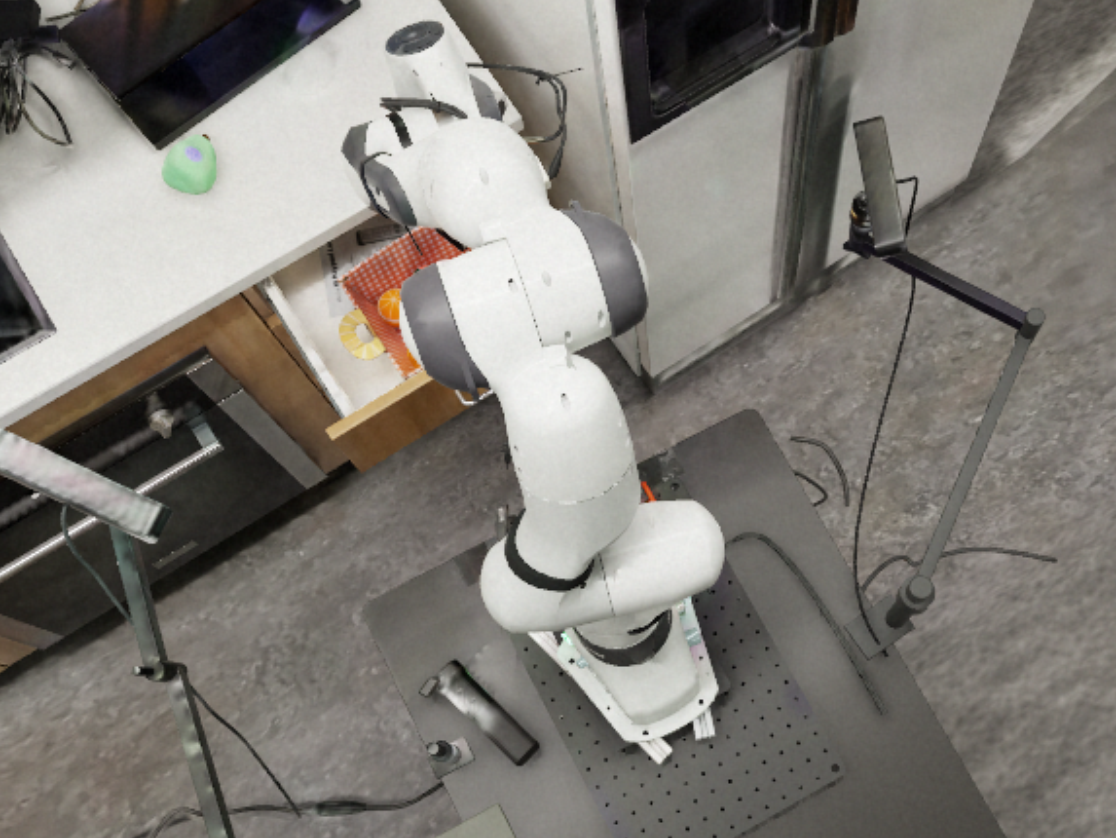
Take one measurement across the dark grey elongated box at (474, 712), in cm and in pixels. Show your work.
Actual size ≈ 16.3 cm
Opposite edges: (436, 674), (525, 763)
Apparent size = √((525 − 436)² + (763 − 674)²) = 126 px
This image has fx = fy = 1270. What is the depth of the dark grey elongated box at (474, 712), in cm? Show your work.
Depth = focal length × actual size / apparent size = 1270 × 16.3 / 126 = 164.3 cm
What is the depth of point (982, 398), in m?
2.598
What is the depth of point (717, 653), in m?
1.681
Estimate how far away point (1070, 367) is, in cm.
261.5
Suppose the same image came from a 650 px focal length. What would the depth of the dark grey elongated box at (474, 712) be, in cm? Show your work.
Depth = focal length × actual size / apparent size = 650 × 16.3 / 126 = 84.1 cm
